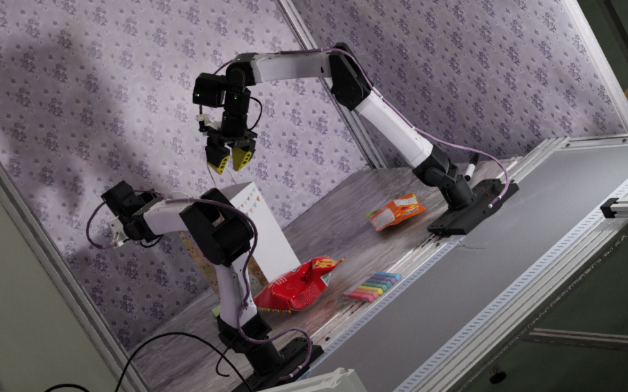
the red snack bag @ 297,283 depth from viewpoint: 3.21 metres
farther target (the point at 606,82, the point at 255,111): the point at 255,111
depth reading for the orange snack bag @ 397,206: 3.44 metres
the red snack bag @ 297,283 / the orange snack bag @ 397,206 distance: 0.37 metres
